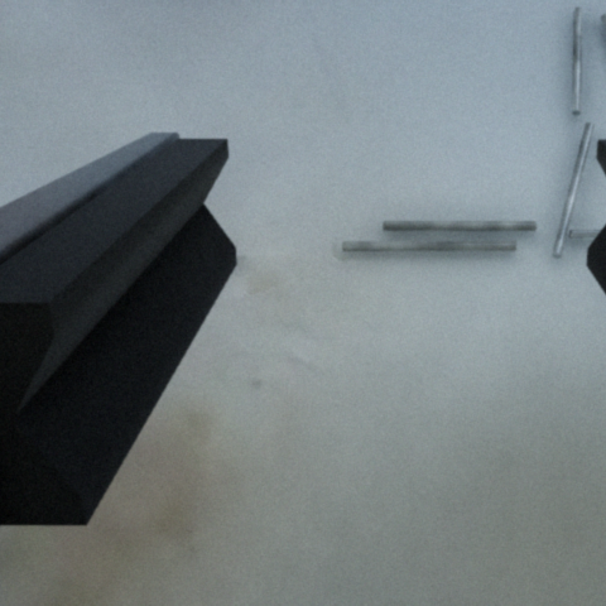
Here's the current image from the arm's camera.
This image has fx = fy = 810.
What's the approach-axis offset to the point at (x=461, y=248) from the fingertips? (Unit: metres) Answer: Around 0.09 metres to go.
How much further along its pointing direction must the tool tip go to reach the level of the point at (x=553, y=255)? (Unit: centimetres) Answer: 9 centimetres or so.
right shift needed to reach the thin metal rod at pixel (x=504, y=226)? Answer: yes
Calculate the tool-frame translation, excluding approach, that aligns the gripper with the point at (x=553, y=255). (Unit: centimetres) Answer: To center the point at (x=553, y=255) on the tool axis, the gripper moves 4 centimetres right and 4 centimetres down.
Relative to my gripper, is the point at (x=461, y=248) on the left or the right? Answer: Right, as far as I can tell.
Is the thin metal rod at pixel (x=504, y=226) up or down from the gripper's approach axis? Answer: To aim directly at the thin metal rod at pixel (x=504, y=226), the end effector must shift, in its own frame, down.
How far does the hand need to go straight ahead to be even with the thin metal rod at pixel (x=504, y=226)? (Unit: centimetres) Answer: The thin metal rod at pixel (x=504, y=226) is 10 centimetres ahead.
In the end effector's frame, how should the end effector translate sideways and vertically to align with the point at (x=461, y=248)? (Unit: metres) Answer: The alignment correction needed for the point at (x=461, y=248) in the gripper frame is 0.02 metres right and 0.04 metres down.
